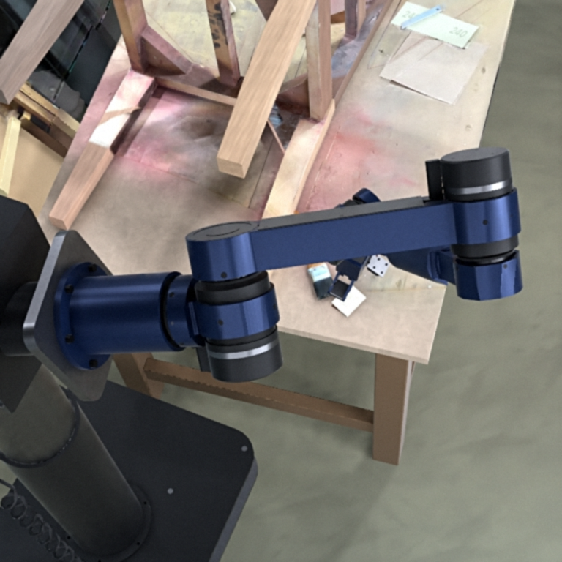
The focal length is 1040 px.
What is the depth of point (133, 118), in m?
2.197
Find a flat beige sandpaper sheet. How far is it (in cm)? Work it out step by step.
Location: (450, 72)
Edges: (398, 45), (471, 74)
Span in the image = √((471 − 398)² + (74 − 45)²) = 79 px
Real span ≈ 17.4 cm
Distance = focal length × real span / span in the image = 1040 × 17.4 / 79 = 229.1 cm
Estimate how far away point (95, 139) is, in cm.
214.9
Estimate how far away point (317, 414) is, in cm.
256.1
